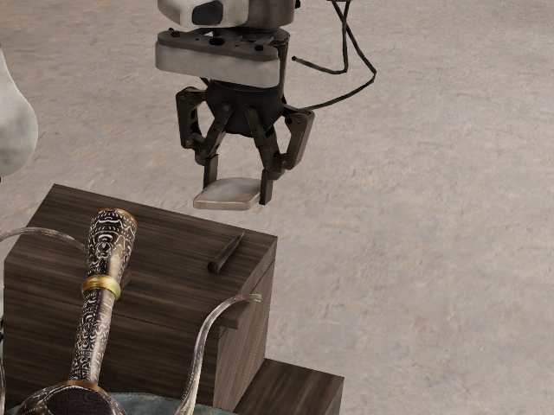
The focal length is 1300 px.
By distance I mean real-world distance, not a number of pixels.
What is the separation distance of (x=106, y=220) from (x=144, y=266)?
86mm

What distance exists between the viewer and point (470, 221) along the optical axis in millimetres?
2301

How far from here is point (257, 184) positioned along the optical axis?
4.425ft

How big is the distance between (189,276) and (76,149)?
1138 mm

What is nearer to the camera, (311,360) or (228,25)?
(228,25)

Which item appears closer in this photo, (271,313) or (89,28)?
(271,313)

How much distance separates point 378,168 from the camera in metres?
2.482

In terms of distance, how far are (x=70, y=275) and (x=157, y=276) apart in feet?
0.289

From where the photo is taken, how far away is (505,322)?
77.98 inches

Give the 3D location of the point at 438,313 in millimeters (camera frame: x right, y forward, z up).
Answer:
(246, 1985, -162)

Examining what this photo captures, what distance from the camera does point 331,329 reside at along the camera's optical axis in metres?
1.907

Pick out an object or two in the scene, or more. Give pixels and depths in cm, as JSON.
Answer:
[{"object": "grey whetstone", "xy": [218, 197], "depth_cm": 129.8}, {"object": "dark chisel", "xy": [212, 268], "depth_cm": 134.0}, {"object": "ornate ewer", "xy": [101, 255], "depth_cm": 125.2}]

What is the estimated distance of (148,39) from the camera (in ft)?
10.018

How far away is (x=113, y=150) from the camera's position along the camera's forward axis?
7.988 feet

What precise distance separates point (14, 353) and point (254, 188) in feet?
1.000

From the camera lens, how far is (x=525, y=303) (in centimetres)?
204.3

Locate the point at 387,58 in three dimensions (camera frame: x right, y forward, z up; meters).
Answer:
(0.263, 3.102, 0.355)

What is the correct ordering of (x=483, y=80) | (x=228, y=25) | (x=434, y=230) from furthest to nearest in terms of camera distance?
(x=483, y=80), (x=434, y=230), (x=228, y=25)
